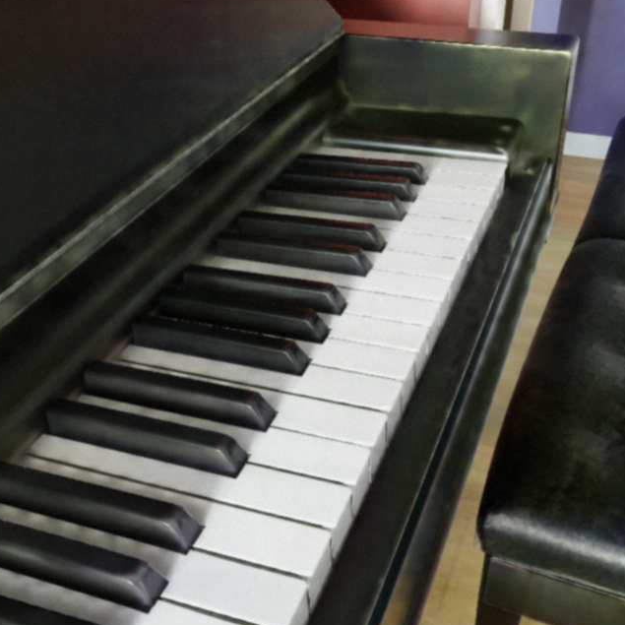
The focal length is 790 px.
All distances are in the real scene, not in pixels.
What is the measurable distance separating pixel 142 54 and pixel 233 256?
0.12 metres

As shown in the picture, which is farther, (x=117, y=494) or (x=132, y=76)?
(x=132, y=76)

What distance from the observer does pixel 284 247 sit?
0.46m

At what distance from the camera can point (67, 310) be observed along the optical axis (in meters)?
0.37

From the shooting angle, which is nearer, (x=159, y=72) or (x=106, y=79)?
(x=106, y=79)

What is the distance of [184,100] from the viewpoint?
0.45m

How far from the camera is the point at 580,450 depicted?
68.4cm

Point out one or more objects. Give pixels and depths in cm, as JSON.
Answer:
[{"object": "white key", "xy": [360, 333], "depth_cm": 40.3}]

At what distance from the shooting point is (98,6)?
1.466 feet

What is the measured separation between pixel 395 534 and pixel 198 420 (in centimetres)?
10.2

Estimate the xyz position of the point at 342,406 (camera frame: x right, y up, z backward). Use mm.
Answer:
(13, -43, -356)

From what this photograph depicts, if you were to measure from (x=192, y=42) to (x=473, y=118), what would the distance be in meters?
0.24

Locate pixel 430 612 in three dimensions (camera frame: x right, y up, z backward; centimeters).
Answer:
(17.0, -43.2, -111.1)

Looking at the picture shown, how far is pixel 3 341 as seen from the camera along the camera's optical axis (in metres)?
0.34

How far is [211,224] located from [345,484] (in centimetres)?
21.3

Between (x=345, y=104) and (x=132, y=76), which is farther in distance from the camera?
(x=345, y=104)

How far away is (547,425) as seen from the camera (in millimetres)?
711

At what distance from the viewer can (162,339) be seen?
40.5 cm
